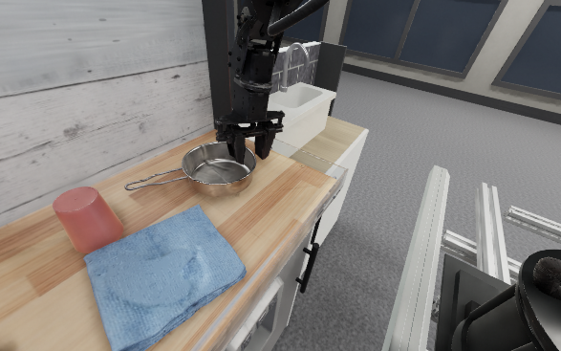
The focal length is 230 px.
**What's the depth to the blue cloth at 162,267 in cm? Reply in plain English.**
The camera sees the blue cloth at 162,267 at a depth of 21.1 centimeters.

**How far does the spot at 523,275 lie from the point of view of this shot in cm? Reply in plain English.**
The camera's distance to the spot at 523,275 comes out to 12.5 centimeters.

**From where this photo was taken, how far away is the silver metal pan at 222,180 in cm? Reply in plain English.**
The scene depth at the silver metal pan at 222,180 is 32.2 centimeters.

